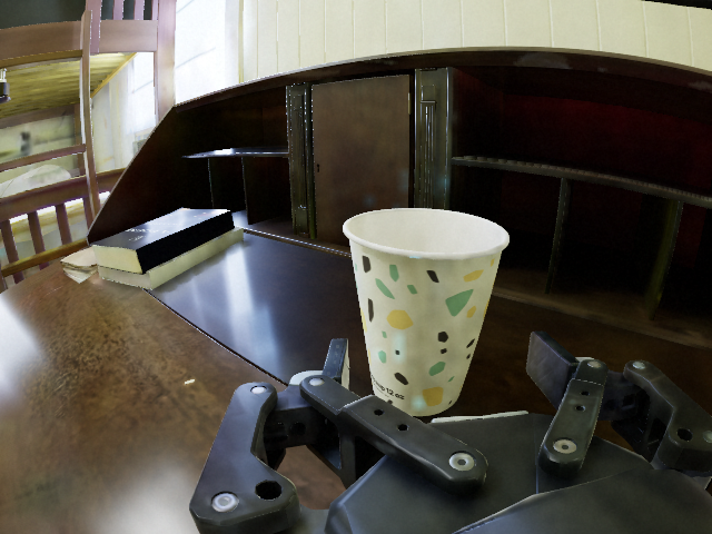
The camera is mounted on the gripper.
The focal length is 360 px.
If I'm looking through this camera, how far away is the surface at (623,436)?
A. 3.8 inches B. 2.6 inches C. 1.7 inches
A
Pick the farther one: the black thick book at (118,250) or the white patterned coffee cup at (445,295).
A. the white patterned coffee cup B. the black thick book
B
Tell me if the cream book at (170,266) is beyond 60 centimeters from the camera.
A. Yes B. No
B
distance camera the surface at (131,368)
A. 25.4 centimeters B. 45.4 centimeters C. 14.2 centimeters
A
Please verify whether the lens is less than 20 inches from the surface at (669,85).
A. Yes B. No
A
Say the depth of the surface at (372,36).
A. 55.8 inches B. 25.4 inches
B
